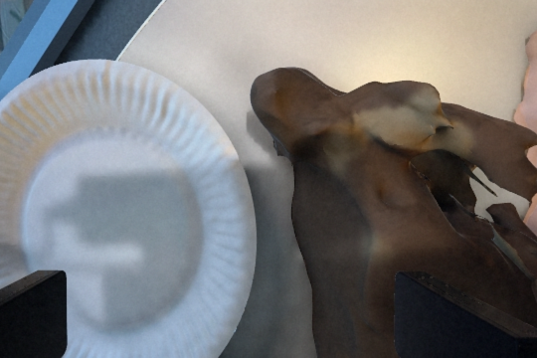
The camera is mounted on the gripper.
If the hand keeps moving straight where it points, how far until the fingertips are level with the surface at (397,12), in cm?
10.1 cm or so.

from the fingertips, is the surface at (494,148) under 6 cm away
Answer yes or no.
no

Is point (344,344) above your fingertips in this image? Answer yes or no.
No.

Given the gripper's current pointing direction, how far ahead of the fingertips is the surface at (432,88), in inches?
I'd say 1.6 in.

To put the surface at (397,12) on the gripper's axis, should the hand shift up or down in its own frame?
It's up in the gripper's frame.

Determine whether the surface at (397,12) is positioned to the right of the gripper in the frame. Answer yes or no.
yes

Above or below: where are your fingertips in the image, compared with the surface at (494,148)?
The fingertips appear below the surface at (494,148) in the image.

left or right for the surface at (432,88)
I'm going with right.

